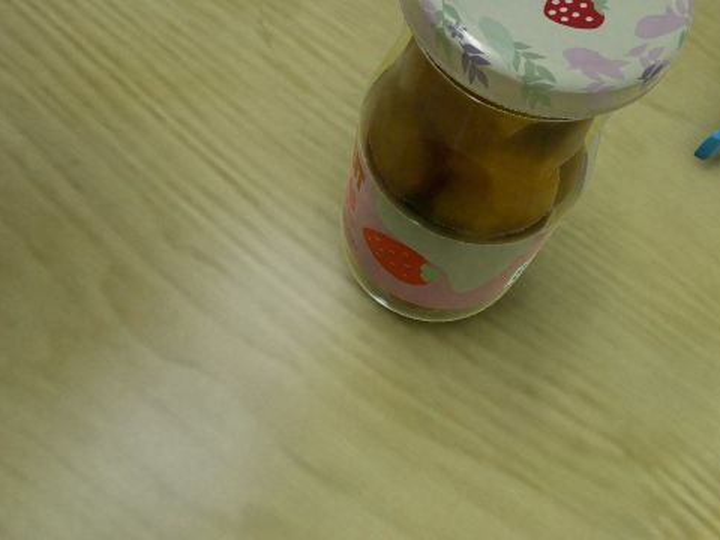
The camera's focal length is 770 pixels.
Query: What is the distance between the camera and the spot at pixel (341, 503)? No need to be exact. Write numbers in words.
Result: twenty-three centimetres
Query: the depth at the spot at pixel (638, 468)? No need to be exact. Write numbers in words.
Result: twenty-four centimetres
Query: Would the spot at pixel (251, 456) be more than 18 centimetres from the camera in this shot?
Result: yes
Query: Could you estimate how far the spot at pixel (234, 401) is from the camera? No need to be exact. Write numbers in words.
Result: twenty-three centimetres
